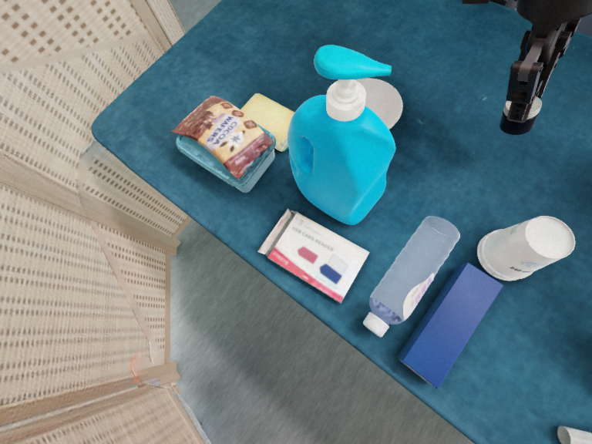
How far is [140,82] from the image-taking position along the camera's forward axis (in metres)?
0.646

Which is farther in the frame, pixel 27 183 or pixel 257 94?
pixel 27 183

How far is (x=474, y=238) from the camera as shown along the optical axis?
45.9cm

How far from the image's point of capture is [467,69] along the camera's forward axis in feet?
1.847

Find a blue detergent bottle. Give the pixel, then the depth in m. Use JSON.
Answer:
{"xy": [347, 183], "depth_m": 0.359}

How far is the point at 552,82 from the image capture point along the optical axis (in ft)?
1.752

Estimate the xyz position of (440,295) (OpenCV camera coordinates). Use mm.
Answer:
(206, 105, 423)

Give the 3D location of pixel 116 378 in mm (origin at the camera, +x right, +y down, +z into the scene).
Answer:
(-504, 441, 838)

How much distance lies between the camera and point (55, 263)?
2.331 feet

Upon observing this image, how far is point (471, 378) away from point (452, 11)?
683 mm

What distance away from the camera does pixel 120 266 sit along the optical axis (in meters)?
0.941

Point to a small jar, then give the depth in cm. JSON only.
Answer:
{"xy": [506, 126], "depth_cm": 41.2}

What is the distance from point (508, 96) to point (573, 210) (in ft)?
0.804

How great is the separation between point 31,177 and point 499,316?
3.133 ft

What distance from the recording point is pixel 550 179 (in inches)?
18.73

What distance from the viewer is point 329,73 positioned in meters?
0.244

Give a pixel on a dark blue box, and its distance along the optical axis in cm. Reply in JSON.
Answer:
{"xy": [445, 331], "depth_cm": 38.6}

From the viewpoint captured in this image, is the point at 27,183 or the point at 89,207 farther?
the point at 89,207

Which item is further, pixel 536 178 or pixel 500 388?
pixel 536 178

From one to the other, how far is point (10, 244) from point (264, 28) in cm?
70.5

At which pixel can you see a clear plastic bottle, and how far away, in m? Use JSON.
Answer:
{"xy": [394, 294], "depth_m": 0.392}

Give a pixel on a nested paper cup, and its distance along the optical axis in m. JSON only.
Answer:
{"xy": [526, 247], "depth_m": 0.357}
